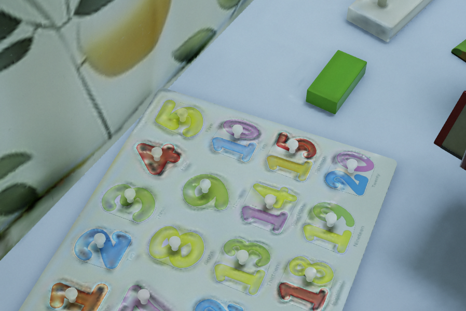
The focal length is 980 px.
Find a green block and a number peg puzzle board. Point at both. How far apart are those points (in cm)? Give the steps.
Green block: at (338, 77), depth ≈ 85.0 cm
Number peg puzzle board: at (190, 283), depth ≈ 71.7 cm
Gap across the image ≈ 20.0 cm
Depth gap = 85.0 - 71.7 = 13.3 cm
Straight-line distance = √(gap across the image² + depth gap²) = √(20.0² + 13.3²) = 24.0 cm
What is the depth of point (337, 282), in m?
0.724
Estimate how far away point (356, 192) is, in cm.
78.0
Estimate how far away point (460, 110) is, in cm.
67.5
